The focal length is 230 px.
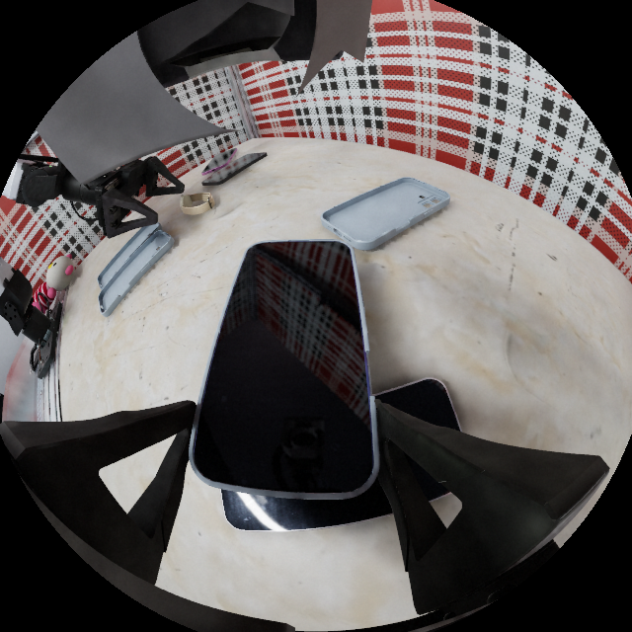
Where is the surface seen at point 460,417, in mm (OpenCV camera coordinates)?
(89, 62, 114)

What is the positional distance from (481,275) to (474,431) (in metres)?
0.131

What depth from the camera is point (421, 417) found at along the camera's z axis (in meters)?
0.111

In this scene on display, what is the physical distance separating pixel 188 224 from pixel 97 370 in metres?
0.245

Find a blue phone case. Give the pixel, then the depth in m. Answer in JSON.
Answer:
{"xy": [208, 483], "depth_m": 0.064}

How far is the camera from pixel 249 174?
1.198 ft

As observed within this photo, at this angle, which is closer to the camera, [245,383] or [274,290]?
[245,383]

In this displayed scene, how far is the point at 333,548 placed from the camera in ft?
0.279

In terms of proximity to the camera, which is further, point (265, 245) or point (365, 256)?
point (365, 256)

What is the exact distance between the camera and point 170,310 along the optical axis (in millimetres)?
205

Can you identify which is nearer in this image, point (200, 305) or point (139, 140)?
point (139, 140)

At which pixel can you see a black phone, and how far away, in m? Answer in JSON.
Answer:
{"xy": [277, 366], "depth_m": 0.097}

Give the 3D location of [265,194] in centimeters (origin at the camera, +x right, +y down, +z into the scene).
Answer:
(-7.4, -17.7, 29.9)

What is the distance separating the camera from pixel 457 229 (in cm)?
20.0

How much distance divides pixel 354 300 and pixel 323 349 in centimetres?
3.3

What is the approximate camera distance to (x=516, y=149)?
0.714 feet

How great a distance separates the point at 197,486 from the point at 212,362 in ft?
0.335

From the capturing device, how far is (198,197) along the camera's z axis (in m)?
0.325

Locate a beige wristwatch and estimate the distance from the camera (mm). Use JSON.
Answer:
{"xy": [185, 200], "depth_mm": 304}

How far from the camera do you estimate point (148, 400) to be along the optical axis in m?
0.154
